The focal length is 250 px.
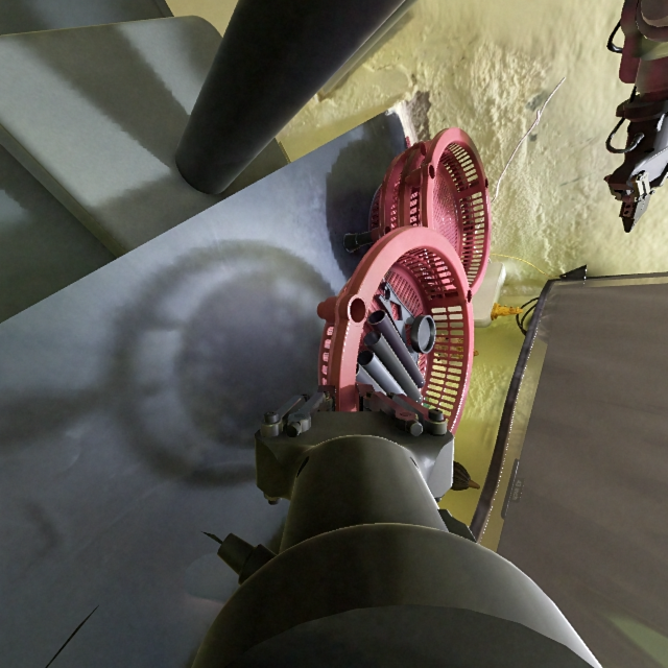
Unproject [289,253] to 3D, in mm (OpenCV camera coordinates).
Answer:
(-75, -138, 423)

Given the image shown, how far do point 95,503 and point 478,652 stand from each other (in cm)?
40.5

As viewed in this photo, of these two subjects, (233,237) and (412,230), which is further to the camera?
(233,237)

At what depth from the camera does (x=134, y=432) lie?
0.971 feet

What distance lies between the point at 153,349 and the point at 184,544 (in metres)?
0.273

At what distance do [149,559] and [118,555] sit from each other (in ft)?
0.127

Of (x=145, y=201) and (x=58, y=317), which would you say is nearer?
(x=58, y=317)

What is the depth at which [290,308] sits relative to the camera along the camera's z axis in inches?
16.97

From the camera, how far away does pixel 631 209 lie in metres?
0.399

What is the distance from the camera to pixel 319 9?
26.4cm

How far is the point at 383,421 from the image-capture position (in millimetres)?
129

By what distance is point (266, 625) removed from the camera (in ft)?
0.104

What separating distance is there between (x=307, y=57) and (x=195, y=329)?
37.1 centimetres

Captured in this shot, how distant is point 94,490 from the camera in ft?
0.905

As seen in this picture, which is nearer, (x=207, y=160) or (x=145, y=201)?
(x=207, y=160)

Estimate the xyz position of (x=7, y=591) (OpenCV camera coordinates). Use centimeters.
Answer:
(-31.3, 24.7, 23.9)

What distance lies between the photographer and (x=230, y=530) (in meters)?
0.383
